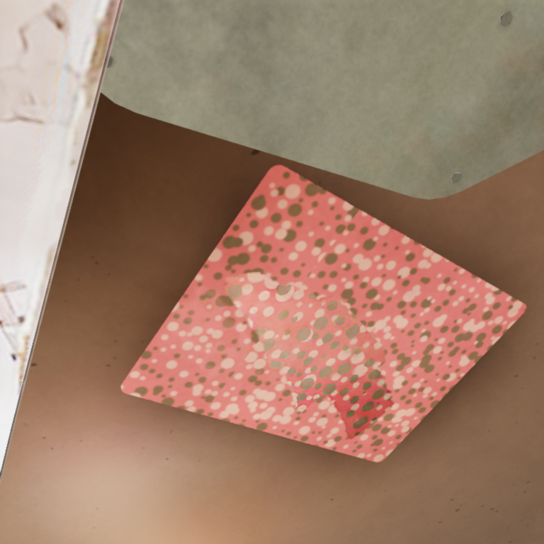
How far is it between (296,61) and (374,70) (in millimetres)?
74

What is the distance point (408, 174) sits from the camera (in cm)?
61.3

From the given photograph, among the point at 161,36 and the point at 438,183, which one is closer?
the point at 161,36

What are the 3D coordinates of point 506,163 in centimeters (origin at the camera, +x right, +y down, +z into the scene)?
(24.6, -11.3, 64.0)

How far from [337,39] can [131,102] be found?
0.593ft

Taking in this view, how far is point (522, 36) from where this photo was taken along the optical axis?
0.563m

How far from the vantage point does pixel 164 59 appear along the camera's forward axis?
486mm

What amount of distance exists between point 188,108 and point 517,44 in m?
0.311

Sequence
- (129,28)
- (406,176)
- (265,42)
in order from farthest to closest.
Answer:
(406,176)
(265,42)
(129,28)

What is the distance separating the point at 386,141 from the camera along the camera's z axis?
1.918 ft

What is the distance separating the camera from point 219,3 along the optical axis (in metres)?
0.474

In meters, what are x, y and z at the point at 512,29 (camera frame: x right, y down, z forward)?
(0.219, -0.221, 0.556)

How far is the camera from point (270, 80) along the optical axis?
0.520 meters

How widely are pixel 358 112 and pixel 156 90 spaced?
0.606 ft

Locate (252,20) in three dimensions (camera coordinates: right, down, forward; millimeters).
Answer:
(-16, -201, 488)

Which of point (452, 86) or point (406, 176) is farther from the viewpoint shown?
point (406, 176)

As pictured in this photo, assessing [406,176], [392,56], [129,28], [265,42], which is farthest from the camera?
[406,176]

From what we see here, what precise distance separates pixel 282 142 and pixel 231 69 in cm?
8.2

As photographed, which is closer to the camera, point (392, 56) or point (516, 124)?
point (392, 56)

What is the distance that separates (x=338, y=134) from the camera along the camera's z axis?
0.567m

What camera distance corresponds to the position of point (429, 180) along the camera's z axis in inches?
24.60

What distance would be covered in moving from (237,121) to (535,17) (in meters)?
0.289

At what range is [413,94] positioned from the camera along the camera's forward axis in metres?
0.565
